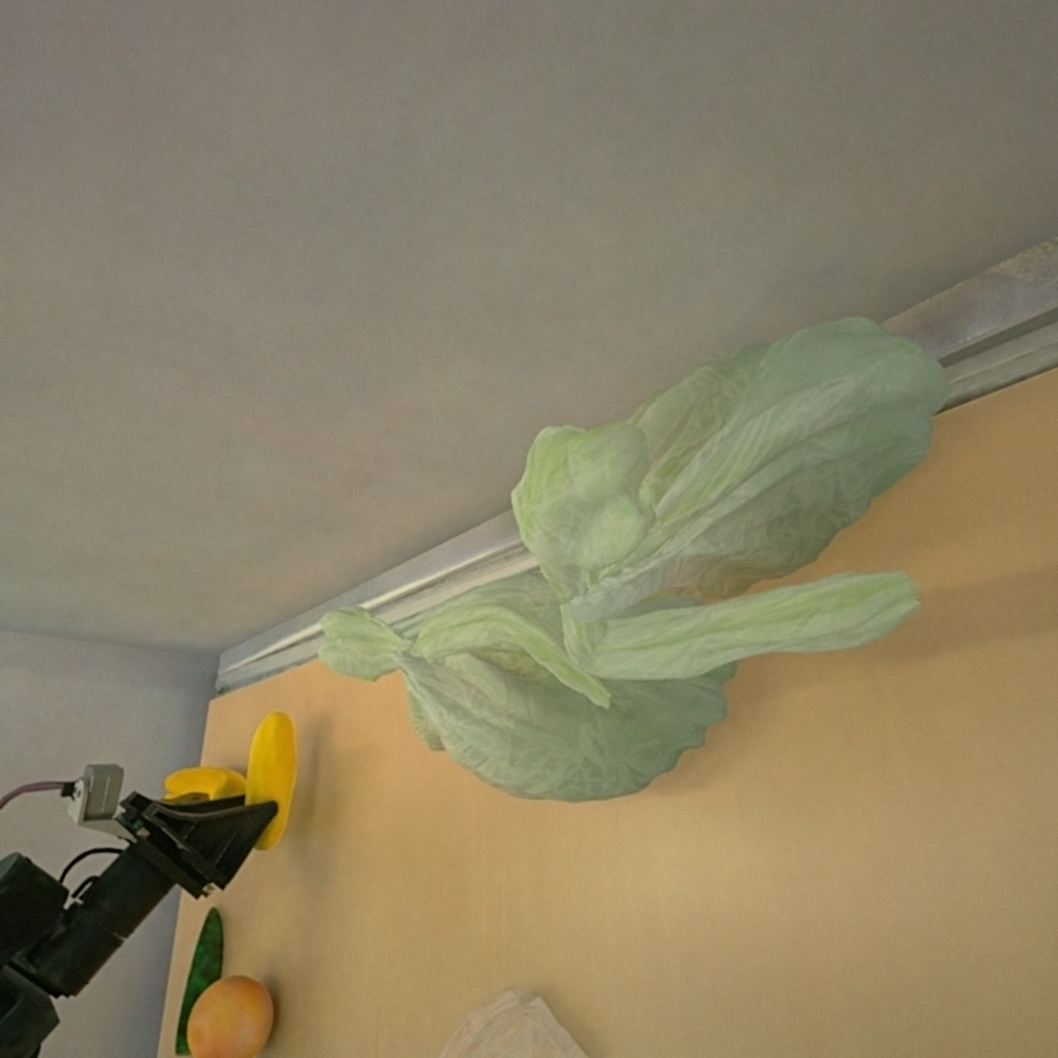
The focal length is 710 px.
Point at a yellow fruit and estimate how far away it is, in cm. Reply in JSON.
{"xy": [271, 739], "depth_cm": 73.1}
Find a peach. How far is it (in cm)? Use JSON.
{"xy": [243, 1001], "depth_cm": 67.6}
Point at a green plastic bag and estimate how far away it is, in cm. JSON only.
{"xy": [707, 450], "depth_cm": 33.5}
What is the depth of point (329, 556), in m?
0.725
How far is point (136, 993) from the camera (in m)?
0.939
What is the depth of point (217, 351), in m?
0.411
